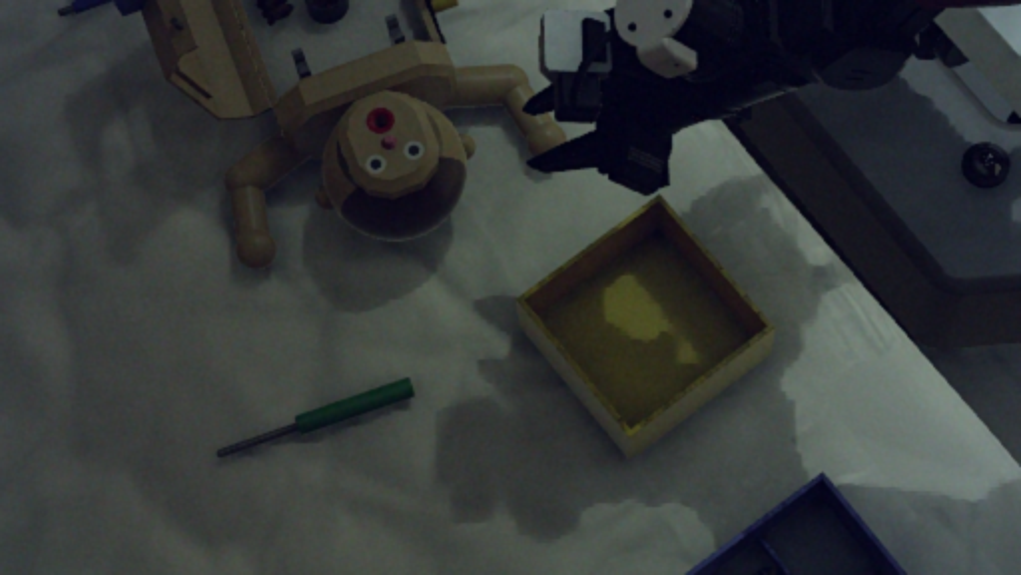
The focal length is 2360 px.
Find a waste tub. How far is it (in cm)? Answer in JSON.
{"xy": [665, 306], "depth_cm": 169.2}
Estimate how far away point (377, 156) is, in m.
1.64
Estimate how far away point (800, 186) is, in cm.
221.7
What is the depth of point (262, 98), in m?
1.72
